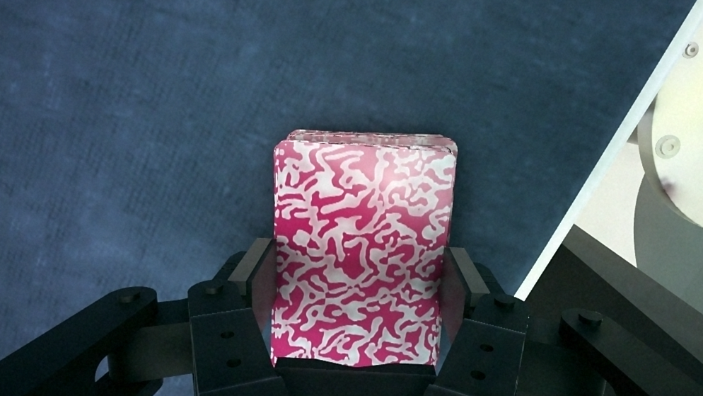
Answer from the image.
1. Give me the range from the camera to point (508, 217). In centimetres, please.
17 cm
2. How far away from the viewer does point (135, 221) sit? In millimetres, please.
178 mm
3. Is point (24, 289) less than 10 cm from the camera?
nope
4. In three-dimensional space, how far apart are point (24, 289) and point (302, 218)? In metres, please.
0.13 m
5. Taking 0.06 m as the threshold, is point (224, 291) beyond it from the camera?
yep
